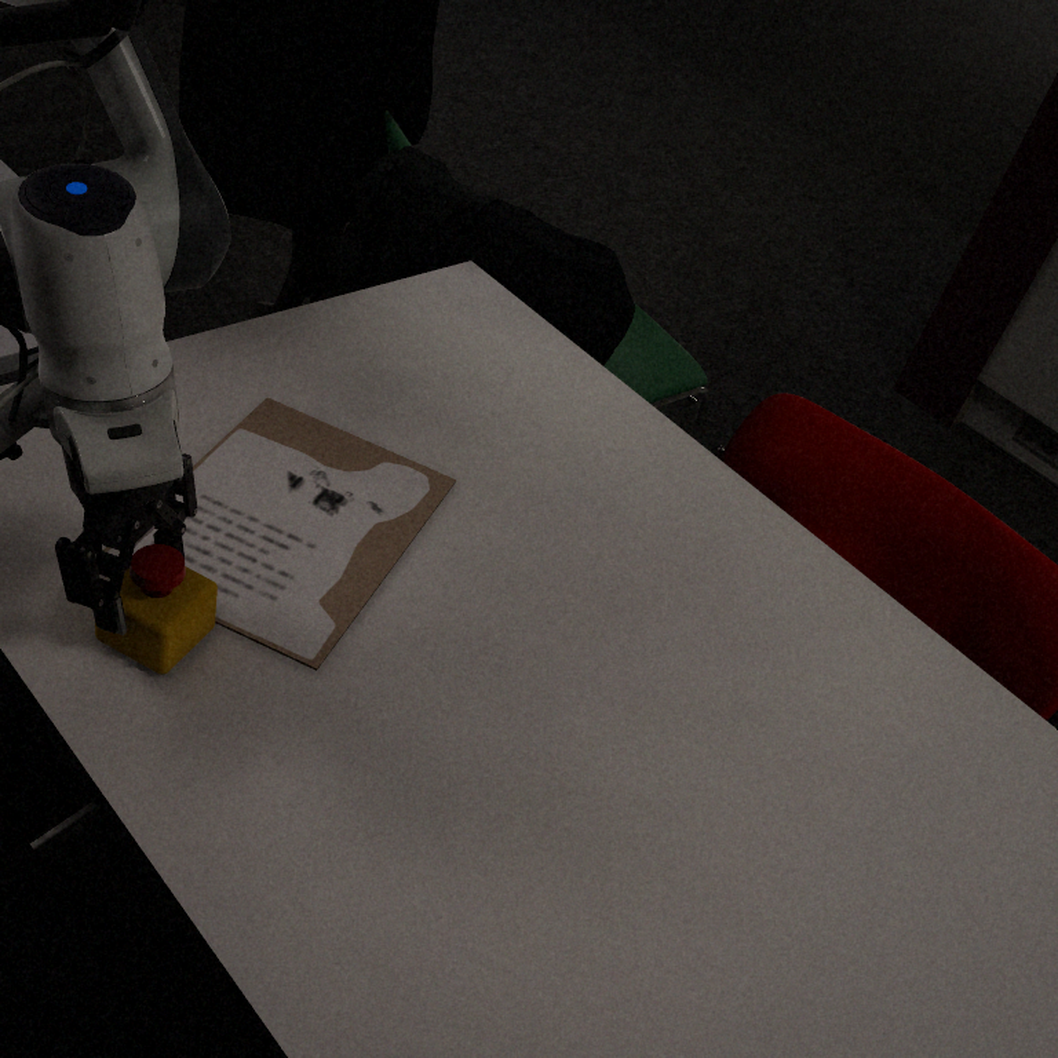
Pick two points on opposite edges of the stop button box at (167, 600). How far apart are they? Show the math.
Physical size ≈ 8.8 cm
Opposite edges: (135, 660), (187, 566)
Size in pixels = √((187 − 135)² + (660 − 566)²) = 107 px
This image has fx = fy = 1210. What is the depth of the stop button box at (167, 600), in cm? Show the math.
Depth = focal length × physical size / size in pixels = 1210 × 8.8 / 107 = 99.5 cm
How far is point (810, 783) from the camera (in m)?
1.027
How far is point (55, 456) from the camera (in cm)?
111.3
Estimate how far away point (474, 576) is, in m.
1.120
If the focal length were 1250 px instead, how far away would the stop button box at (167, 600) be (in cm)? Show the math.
Depth = focal length × physical size / size in pixels = 1250 × 8.8 / 107 = 102.8 cm
